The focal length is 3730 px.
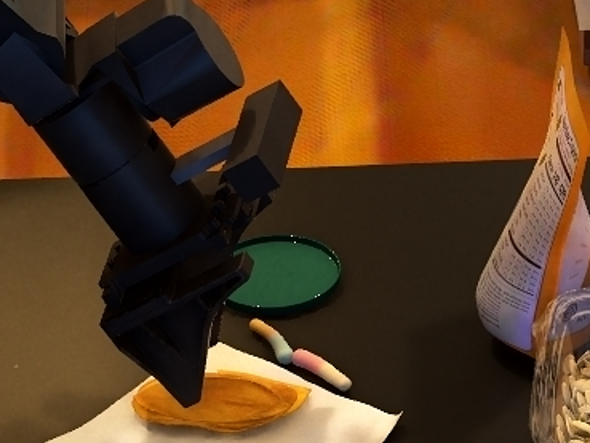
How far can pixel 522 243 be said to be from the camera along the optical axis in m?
2.325

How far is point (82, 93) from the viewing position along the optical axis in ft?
7.231

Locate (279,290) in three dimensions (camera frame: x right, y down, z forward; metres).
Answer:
(-0.011, 0.045, 2.449)

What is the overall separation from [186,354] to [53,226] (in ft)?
0.968

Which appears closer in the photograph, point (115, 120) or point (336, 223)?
point (115, 120)

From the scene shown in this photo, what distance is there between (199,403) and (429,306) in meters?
0.194

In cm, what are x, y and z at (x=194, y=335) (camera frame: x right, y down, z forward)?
(-6.1, 6.9, 225.7)

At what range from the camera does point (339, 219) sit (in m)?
2.527

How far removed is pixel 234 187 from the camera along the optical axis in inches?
86.18

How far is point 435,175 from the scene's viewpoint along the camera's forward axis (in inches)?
101.31

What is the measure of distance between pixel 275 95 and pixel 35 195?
377 millimetres

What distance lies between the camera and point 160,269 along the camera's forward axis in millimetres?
2236

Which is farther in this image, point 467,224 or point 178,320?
point 467,224

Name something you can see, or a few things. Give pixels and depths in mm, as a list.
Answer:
- snack pouch [562, 251]: 2292 mm

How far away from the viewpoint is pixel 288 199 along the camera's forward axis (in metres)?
2.553

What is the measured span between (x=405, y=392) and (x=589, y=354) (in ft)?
0.399

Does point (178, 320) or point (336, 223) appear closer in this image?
point (178, 320)

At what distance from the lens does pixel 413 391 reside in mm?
2349
